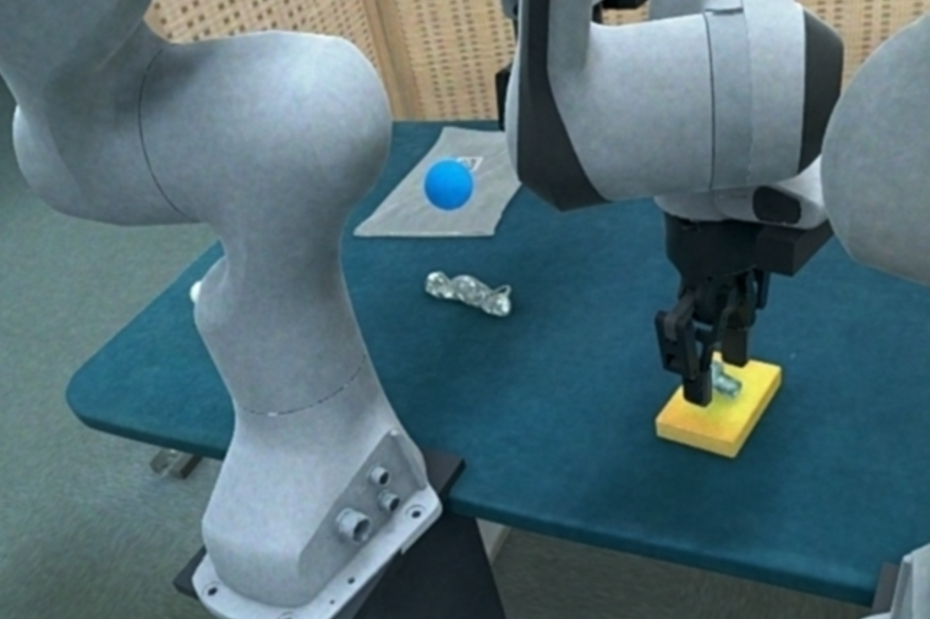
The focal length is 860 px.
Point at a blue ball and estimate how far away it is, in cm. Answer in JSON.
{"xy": [454, 191], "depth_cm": 106.7}
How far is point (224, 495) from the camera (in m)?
0.665
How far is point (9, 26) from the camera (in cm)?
40.6
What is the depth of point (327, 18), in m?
1.355
